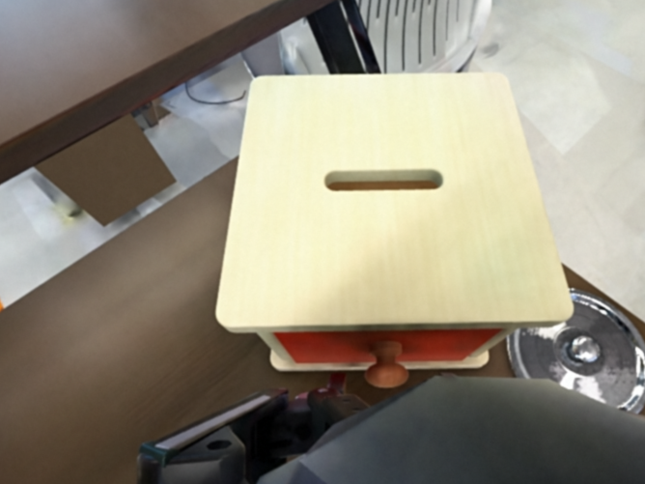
**Question:** Where along the depth axis is the wooden box at (382, 198), counting from the camera (mm)? Number only.
**Answer:** 168

**Question:** In terms of depth, which comes first from the camera: pixel (641, 124) or pixel (630, 232)?
**Answer:** pixel (630, 232)

**Question:** Need depth of pixel (38, 273) from the camera. I need it in mm. Number only.
**Answer:** 1133

**Question:** How far away does pixel (571, 202) sit from the point where this was shot (mm)? Number only.
**Answer:** 1111

**Question:** Which one is farther, camera-wise: pixel (641, 157) or pixel (616, 62)?
**Answer:** pixel (616, 62)

**Question:** Where along the depth axis is pixel (570, 101), counting from the camera (mm)? Number only.
**Answer:** 1342

